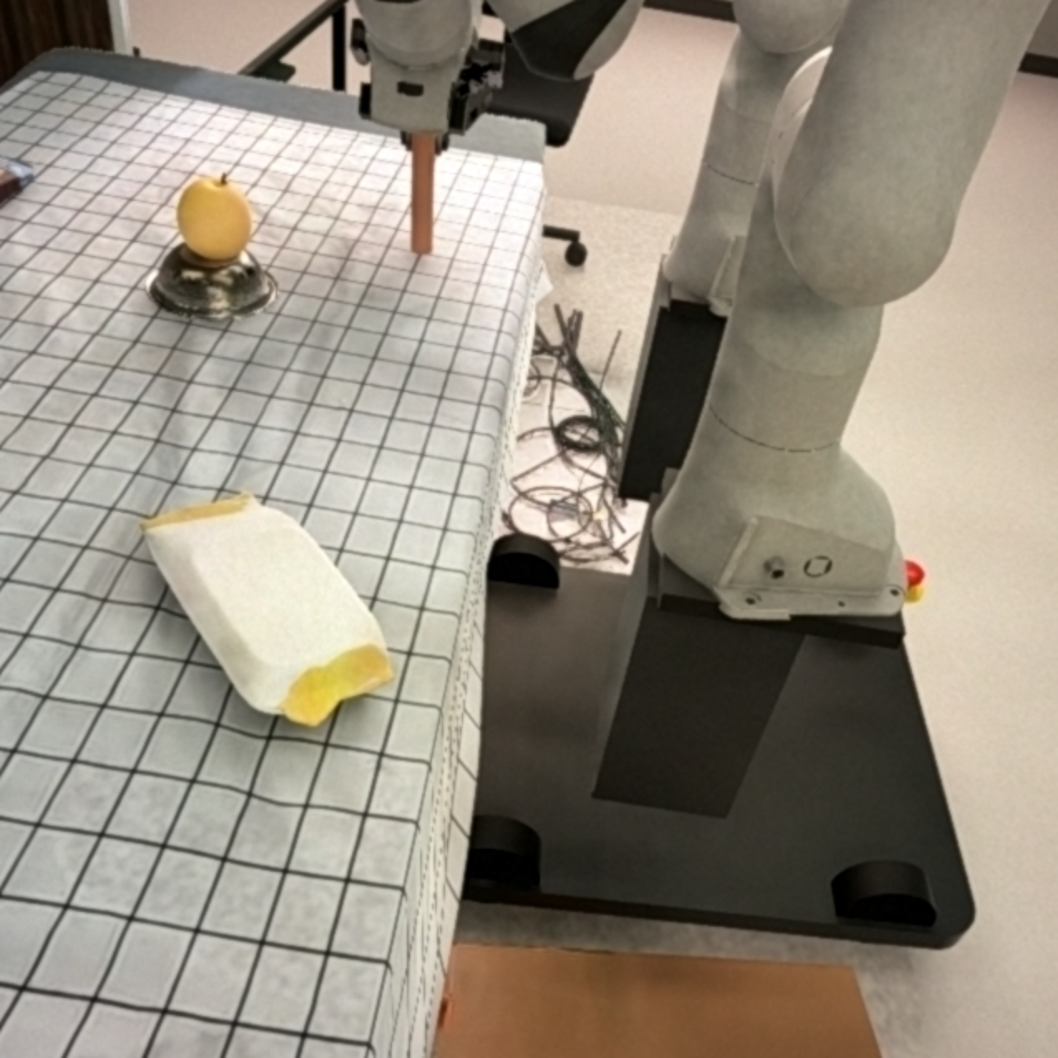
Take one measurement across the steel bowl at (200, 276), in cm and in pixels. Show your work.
Actual span ≈ 13.3 cm
Edges: (149, 277), (278, 291)
Span in pixels = √((278 − 149)² + (291 − 277)²) = 130 px
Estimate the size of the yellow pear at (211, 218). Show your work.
Actual span ≈ 7.3 cm
Edges: (177, 226), (250, 210)
Span in pixels = √((250 − 177)² + (226 − 210)²) = 75 px
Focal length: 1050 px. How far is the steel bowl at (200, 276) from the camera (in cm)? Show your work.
Distance from the camera = focal length × actual span ÷ span in pixels = 1050 × 13.3 ÷ 130 = 107.4 cm
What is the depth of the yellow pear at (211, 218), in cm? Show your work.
Distance from the camera = focal length × actual span ÷ span in pixels = 1050 × 7.3 ÷ 75 = 102.2 cm
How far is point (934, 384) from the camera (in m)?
2.529
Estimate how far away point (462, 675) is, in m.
0.882
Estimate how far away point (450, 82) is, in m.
0.862
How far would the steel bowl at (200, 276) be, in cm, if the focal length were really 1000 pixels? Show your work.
Distance from the camera = focal length × actual span ÷ span in pixels = 1000 × 13.3 ÷ 130 = 102.3 cm
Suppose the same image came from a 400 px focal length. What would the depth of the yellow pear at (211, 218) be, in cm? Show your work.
Distance from the camera = focal length × actual span ÷ span in pixels = 400 × 7.3 ÷ 75 = 38.9 cm
